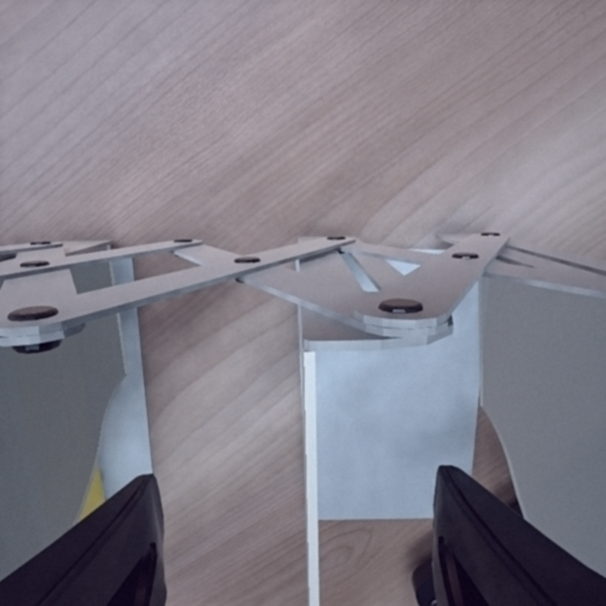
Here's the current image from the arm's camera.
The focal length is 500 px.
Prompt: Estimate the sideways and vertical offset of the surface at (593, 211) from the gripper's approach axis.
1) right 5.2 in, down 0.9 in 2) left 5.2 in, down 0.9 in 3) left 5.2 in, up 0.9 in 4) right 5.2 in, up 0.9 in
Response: 4) right 5.2 in, up 0.9 in

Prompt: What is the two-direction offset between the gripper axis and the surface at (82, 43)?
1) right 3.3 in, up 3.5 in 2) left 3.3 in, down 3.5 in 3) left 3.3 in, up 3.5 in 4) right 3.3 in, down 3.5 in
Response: 3) left 3.3 in, up 3.5 in

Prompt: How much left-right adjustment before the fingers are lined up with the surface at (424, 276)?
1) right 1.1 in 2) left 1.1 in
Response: 1) right 1.1 in

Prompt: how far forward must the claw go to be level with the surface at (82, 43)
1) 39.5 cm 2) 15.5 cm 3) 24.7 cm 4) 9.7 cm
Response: 2) 15.5 cm

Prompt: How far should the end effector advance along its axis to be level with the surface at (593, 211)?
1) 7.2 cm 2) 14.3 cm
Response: 2) 14.3 cm

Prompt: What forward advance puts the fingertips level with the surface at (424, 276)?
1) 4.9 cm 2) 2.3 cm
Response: 2) 2.3 cm

